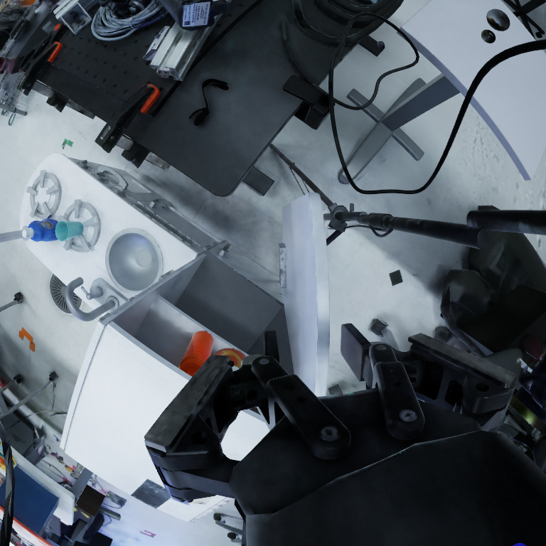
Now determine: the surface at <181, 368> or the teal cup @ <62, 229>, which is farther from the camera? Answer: teal cup @ <62, 229>
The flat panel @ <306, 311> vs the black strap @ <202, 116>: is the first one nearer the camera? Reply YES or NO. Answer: YES
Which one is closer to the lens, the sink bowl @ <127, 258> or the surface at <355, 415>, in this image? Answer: surface at <355, 415>
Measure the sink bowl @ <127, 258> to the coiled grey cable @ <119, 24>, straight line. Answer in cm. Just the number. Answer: 55.1
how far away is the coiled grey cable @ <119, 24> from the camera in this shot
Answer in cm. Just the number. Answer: 24.0
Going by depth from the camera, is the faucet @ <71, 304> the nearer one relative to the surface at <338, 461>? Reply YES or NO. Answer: NO
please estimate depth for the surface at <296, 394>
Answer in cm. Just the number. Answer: 8.7
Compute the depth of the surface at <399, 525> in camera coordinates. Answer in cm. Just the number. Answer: 2.4
